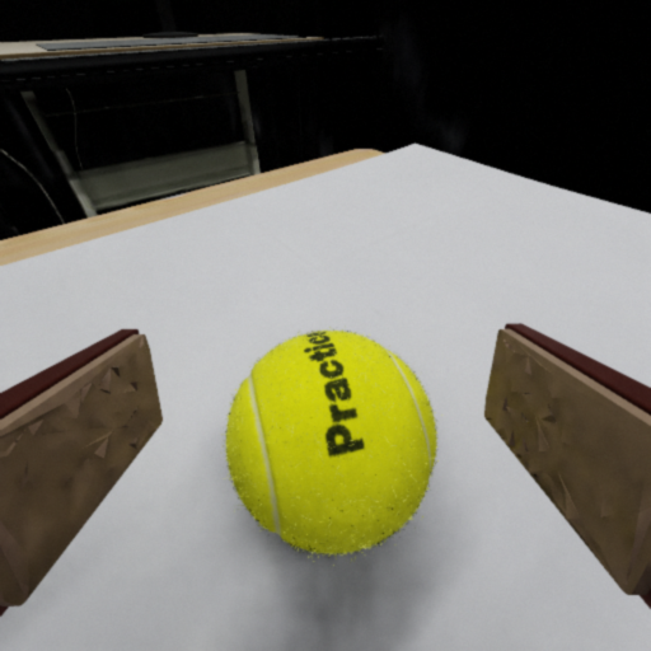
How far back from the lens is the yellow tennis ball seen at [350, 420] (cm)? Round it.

About 8cm

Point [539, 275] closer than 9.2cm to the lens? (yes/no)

No

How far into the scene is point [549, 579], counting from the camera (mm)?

About 106mm

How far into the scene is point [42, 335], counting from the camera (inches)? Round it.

About 7in

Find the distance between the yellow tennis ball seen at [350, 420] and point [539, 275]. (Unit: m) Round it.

About 0.22m

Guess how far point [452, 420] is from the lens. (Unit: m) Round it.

About 0.15m

